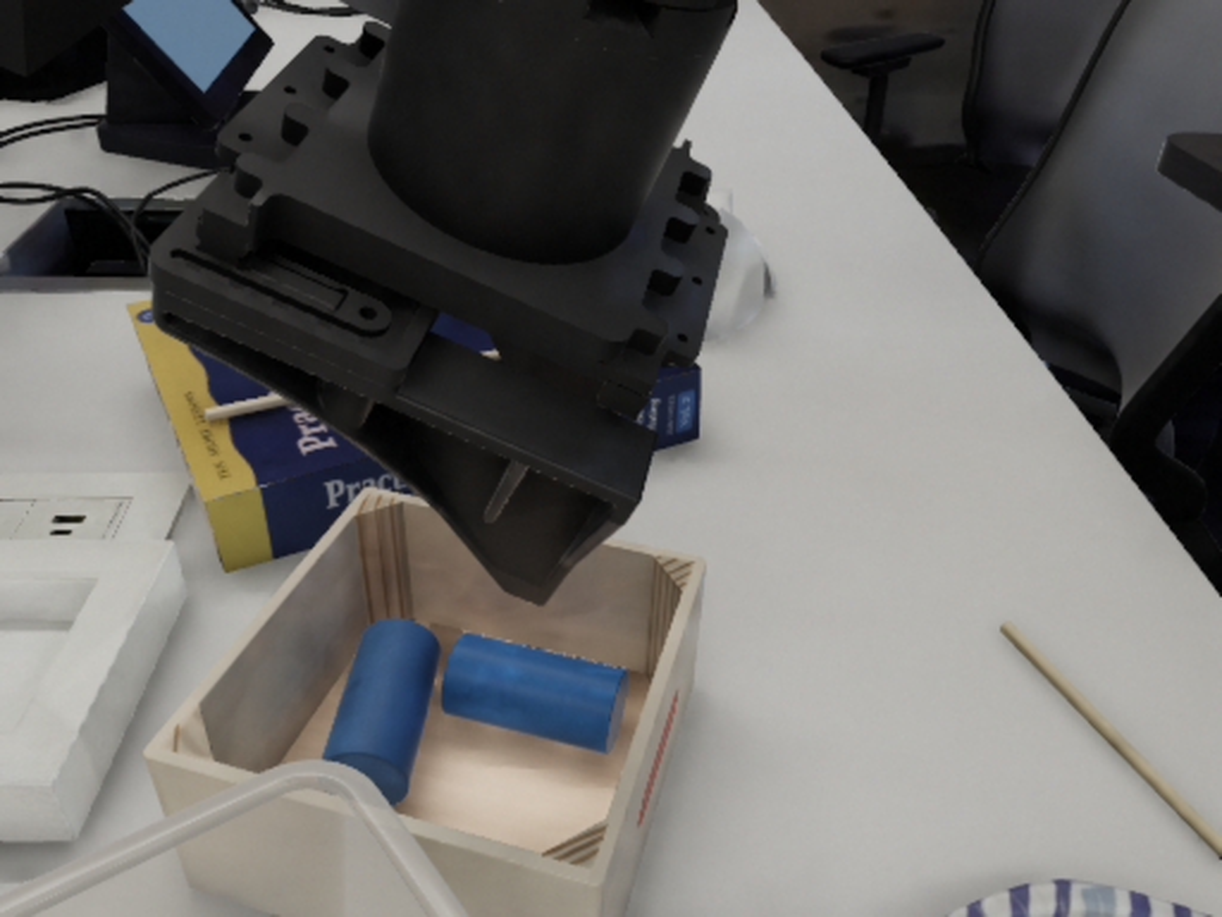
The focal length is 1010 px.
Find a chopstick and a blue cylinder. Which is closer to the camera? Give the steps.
Chopstick: at (1015, 636), depth ≈ 40.9 cm
Blue cylinder: at (516, 703), depth ≈ 34.3 cm
Comparison: 34.3 < 40.9
Closer: blue cylinder
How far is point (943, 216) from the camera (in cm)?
170.6
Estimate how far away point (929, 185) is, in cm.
181.2
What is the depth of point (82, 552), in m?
0.39
